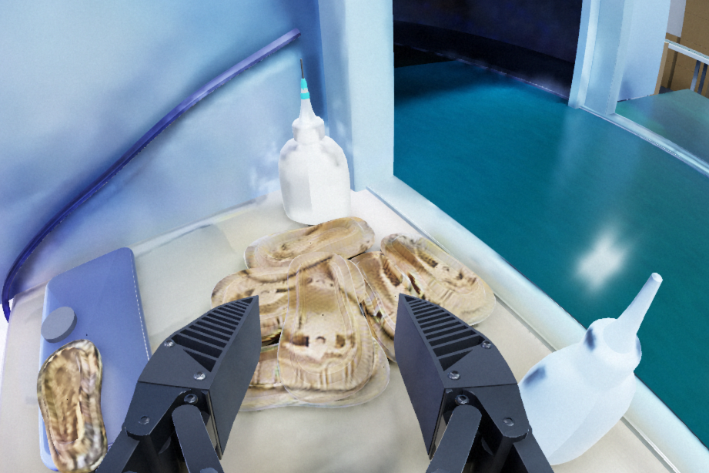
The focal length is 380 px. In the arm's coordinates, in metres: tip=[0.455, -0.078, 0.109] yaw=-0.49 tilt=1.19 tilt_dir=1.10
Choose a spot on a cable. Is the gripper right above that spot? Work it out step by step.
Cable: at (18, 261)
Spot straight below the gripper: (331, 344)
Gap right in the image ~ -0.233 m
Gap up in the image ~ 0.059 m
Image right, in the arm's axes = (cos(yaw), sin(yaw)) = (cos(-0.49), sin(-0.49)) = (0.882, -0.471)
Image up, in the arm's axes = (-sin(yaw), cos(yaw)) = (0.471, 0.882)
Move = gap right * image right + gap up * image up = -0.233 * (0.882, -0.471) + 0.059 * (0.471, 0.882) = (-0.178, 0.162) m
Goal = tip + move = (0.455, -0.078) + (-0.178, 0.162) = (0.277, 0.084) m
Distance to move = sqrt((-0.178)**2 + 0.162**2) = 0.241 m
Lined up (within 0.02 m)? 0.241 >= 0.02, so no
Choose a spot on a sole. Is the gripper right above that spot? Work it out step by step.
Sole: at (329, 320)
Spot straight below the gripper: (331, 344)
Gap right in the image ~ 0.000 m
Gap up in the image ~ 0.013 m
Image right, in the arm's axes = (cos(yaw), sin(yaw)) = (cos(-0.49), sin(-0.49)) = (0.882, -0.471)
Image up, in the arm's axes = (-sin(yaw), cos(yaw)) = (0.471, 0.882)
Move = gap right * image right + gap up * image up = 0.000 * (0.882, -0.471) + 0.013 * (0.471, 0.882) = (0.006, 0.011) m
Goal = tip + move = (0.455, -0.078) + (0.006, 0.011) = (0.461, -0.067) m
Distance to move = sqrt(0.006**2 + 0.011**2) = 0.013 m
Lined up (within 0.02 m)? 0.013 < 0.02, so yes
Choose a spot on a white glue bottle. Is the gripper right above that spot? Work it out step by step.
White glue bottle: at (319, 162)
Spot straight below the gripper: (331, 344)
Gap right in the image ~ -0.005 m
Gap up in the image ~ 0.118 m
Image right, in the arm's axes = (cos(yaw), sin(yaw)) = (cos(-0.49), sin(-0.49)) = (0.882, -0.471)
Image up, in the arm's axes = (-sin(yaw), cos(yaw)) = (0.471, 0.882)
Move = gap right * image right + gap up * image up = -0.005 * (0.882, -0.471) + 0.118 * (0.471, 0.882) = (0.051, 0.106) m
Goal = tip + move = (0.455, -0.078) + (0.051, 0.106) = (0.506, 0.028) m
Distance to move = sqrt(0.051**2 + 0.106**2) = 0.118 m
Lined up (within 0.02 m)? 0.118 >= 0.02, so no
